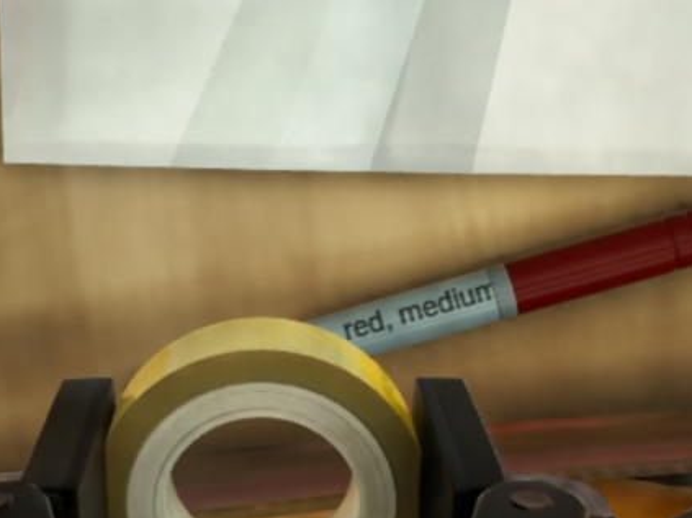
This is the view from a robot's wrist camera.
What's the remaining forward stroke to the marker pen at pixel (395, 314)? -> 88 mm
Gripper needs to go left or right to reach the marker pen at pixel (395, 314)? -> right
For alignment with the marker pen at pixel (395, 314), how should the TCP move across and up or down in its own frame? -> right 30 mm, down 12 mm
